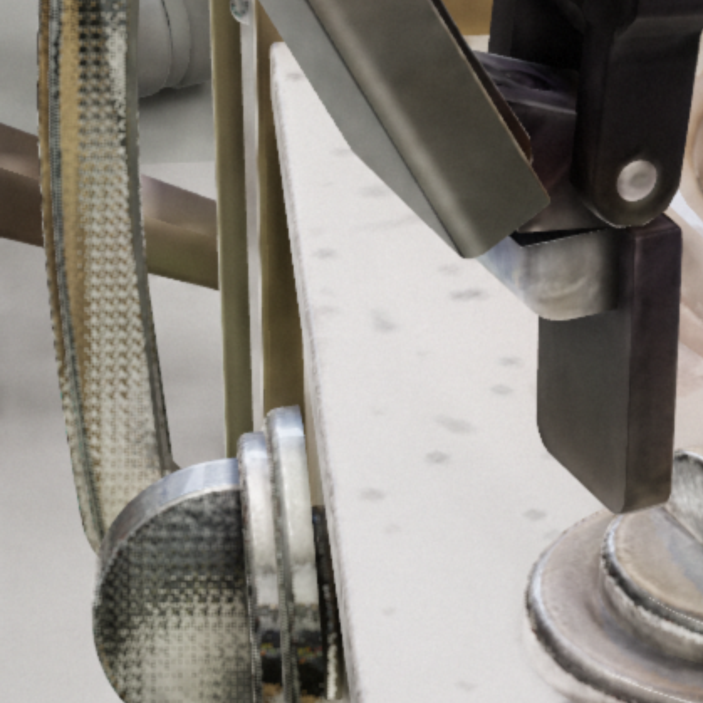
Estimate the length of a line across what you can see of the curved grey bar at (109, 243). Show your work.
Actual size ~ 1.7 cm
Edges: (45, 248), (145, 241)
Size in pixels = sqrt((145 - 45)**2 + (248 - 241)**2) = 100 px
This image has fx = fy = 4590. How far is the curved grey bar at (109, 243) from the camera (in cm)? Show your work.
Distance = focal length * actual size / size in pixels = 4590 * 1.7 / 100 = 78.0 cm
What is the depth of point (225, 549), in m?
0.642
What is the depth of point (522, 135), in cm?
48.6
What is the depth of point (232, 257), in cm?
101.3
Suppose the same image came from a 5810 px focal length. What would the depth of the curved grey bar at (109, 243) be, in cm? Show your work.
Distance = focal length * actual size / size in pixels = 5810 * 1.7 / 100 = 98.8 cm
